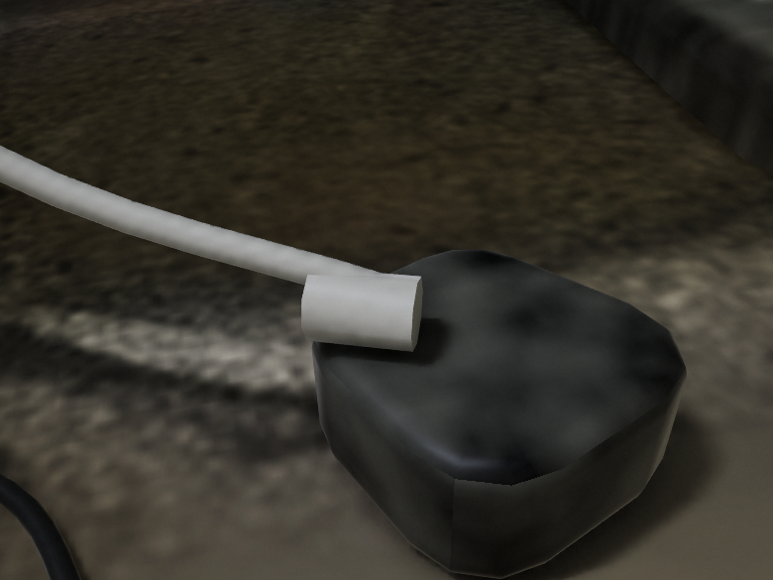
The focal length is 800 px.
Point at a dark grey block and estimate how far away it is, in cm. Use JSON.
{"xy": [451, 435], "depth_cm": 15.2}
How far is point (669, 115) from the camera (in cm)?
32.1
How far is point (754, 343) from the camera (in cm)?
21.6
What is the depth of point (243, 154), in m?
0.33
